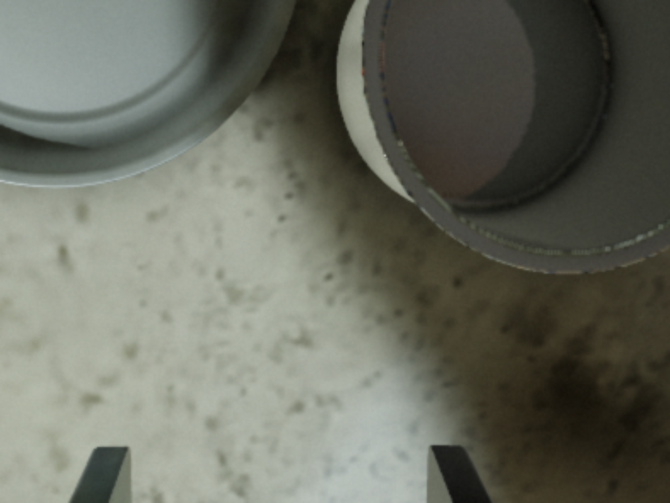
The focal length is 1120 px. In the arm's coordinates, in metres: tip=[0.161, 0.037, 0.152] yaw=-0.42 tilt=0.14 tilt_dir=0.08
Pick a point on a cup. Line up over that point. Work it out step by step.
Cup: pixel (524, 5)
Going straight down, the gripper lands at: (214, 337)
Gap right in the picture ≈ 0.094 m
Gap up in the picture ≈ 0.100 m
Picture right, in the arm's axes = (cos(yaw), sin(yaw)) = (cos(-0.42), sin(-0.42)) = (0.913, -0.408)
Picture up, in the arm's axes = (-sin(yaw), cos(yaw)) = (0.408, 0.913)
Move = gap right × picture right + gap up × picture up = 0.094 × (0.913, -0.408) + 0.100 × (0.408, 0.913) = (0.127, 0.053) m
Target = tip + move = (0.161, 0.037) + (0.127, 0.053) = (0.288, 0.090) m
Length of the move = √(0.127² + 0.053²) = 0.138 m
Lined up to begin with (within 0.02 m)? 0.138 ≥ 0.02, so no
